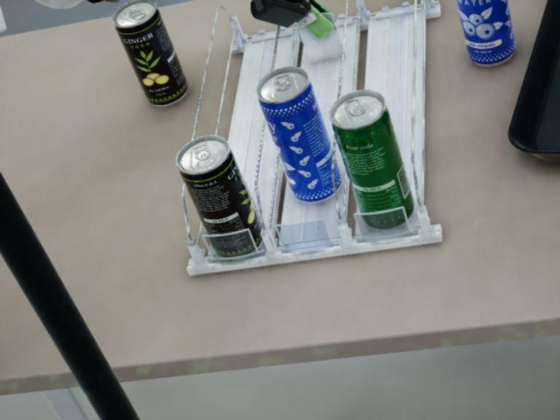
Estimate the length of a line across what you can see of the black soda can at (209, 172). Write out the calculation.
True span ≈ 9.4 cm
Endpoints: (196, 138), (233, 231)
Span in the image = sqrt((233 - 196)^2 + (231 - 138)^2) = 100 px
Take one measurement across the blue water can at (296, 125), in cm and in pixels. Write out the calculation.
True span ≈ 13.9 cm
Endpoints: (277, 68), (321, 201)
Span in the image = sqrt((321 - 277)^2 + (201 - 68)^2) = 140 px
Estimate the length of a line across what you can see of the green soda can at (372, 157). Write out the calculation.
True span ≈ 5.1 cm
Endpoints: (345, 166), (399, 150)
Span in the image = sqrt((399 - 345)^2 + (166 - 150)^2) = 56 px
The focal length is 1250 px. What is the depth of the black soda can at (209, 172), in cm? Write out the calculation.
Distance = focal length * true span / span in the image = 1250 * 9.4 / 100 = 117.5 cm
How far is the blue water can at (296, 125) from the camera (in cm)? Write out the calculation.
Distance = focal length * true span / span in the image = 1250 * 13.9 / 140 = 124.1 cm
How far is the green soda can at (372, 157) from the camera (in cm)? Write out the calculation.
Distance = focal length * true span / span in the image = 1250 * 5.1 / 56 = 113.8 cm
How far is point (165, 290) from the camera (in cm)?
121.5
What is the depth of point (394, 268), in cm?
115.0
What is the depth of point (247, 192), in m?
1.17
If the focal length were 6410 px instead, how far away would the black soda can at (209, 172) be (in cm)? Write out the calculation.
Distance = focal length * true span / span in the image = 6410 * 9.4 / 100 = 602.5 cm
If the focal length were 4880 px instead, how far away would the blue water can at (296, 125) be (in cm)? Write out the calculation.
Distance = focal length * true span / span in the image = 4880 * 13.9 / 140 = 484.5 cm
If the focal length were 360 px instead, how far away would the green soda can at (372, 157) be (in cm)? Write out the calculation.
Distance = focal length * true span / span in the image = 360 * 5.1 / 56 = 32.8 cm
